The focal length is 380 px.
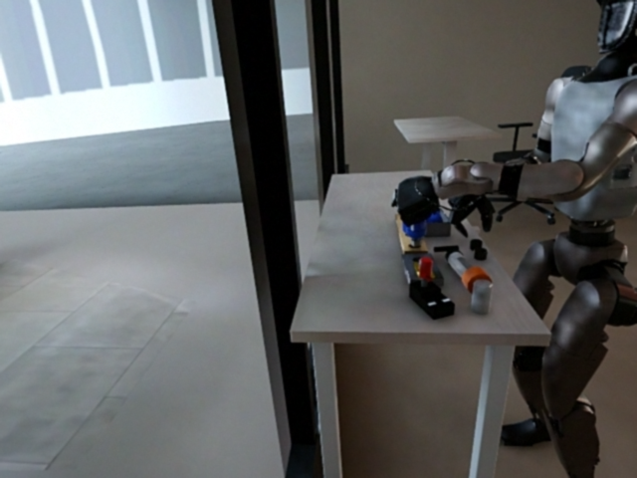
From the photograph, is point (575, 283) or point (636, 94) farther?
point (575, 283)

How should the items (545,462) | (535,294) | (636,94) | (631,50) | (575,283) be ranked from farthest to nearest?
(545,462) > (535,294) > (575,283) > (631,50) > (636,94)

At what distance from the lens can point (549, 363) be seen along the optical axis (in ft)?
2.896

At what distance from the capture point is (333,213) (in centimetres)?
128.2

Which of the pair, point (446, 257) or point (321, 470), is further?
point (321, 470)

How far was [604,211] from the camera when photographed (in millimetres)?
807

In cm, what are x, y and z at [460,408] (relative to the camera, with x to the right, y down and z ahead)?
(52.6, 63.0, 141.2)

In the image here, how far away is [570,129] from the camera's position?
79.0 centimetres

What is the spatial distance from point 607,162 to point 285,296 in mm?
684

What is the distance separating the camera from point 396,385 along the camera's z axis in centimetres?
153.6

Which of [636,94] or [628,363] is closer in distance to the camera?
[636,94]

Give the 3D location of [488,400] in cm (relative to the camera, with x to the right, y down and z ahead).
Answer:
(34.8, 33.1, 78.0)

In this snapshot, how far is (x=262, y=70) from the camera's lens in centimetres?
71.6

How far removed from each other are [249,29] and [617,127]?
661 mm

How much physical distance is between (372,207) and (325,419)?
71.1 centimetres

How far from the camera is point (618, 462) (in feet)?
3.886

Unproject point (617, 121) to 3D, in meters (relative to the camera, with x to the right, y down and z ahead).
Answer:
(0.506, -0.198, 0.644)

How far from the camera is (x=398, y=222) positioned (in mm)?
1105

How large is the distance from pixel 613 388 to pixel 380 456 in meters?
0.949

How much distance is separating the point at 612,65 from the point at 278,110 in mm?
656

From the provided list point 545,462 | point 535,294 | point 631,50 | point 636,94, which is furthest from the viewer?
point 545,462

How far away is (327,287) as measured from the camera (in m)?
0.835

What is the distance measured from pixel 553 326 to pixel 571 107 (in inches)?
19.11
